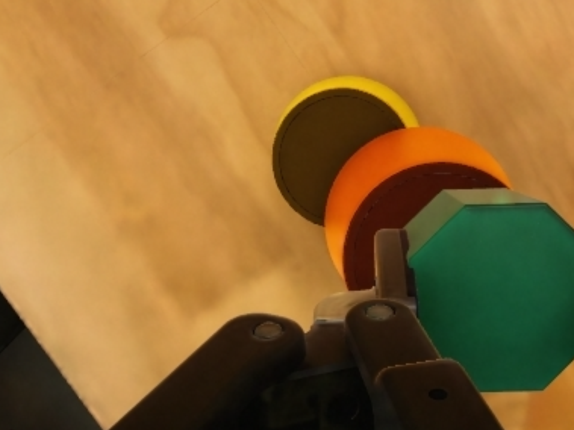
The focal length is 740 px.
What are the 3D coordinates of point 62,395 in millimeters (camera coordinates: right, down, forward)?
(-361, 293, 1225)

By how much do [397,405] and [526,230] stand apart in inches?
2.39

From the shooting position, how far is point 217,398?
0.331 feet

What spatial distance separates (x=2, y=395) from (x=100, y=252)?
95.1 cm

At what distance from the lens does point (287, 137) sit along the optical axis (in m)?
0.298

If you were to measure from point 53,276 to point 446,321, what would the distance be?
1.003 ft

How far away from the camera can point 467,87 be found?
0.369 meters

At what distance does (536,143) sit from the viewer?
0.368 metres

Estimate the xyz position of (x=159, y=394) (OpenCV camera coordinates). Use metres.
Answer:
(-0.017, 0.025, 0.102)

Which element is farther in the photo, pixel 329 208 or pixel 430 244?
pixel 329 208

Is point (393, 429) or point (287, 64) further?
point (287, 64)

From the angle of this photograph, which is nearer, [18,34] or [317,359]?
[317,359]

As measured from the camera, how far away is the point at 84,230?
15.76 inches

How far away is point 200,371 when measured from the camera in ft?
0.352

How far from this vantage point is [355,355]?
11.5 cm

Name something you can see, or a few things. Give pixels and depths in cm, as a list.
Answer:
- yellow cup (318, 130): 29.7 cm

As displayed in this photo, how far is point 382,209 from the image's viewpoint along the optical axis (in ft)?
0.700

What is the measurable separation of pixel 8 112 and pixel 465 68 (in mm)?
240
